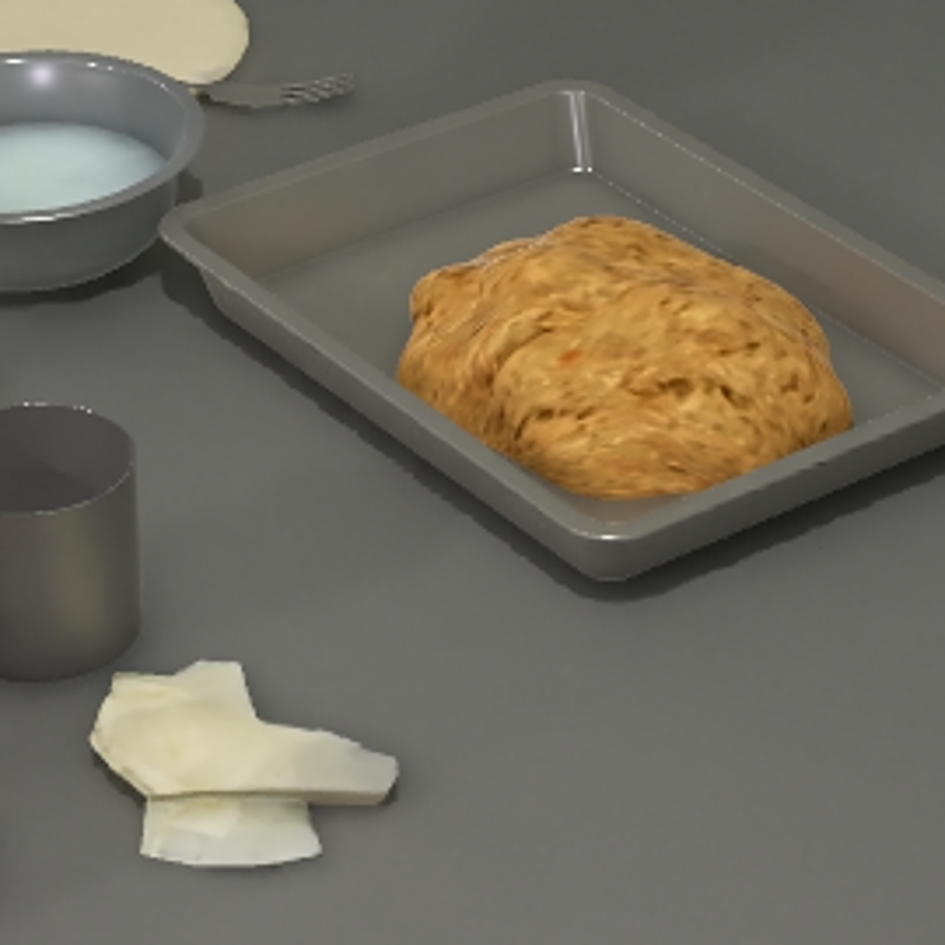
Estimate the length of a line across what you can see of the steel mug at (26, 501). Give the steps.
True span ~ 12.7 cm
Edges: (26, 403), (26, 682)
Apparent span = 682 - 403 = 279 px
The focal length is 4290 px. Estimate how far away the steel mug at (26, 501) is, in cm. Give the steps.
Depth = focal length * true span / apparent span = 4290 * 12.7 / 279 = 195.3 cm
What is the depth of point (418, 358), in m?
2.079
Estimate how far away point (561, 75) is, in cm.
239.5
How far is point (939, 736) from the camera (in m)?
1.844
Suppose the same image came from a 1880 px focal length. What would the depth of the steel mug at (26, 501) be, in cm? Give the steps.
Depth = focal length * true span / apparent span = 1880 * 12.7 / 279 = 85.6 cm
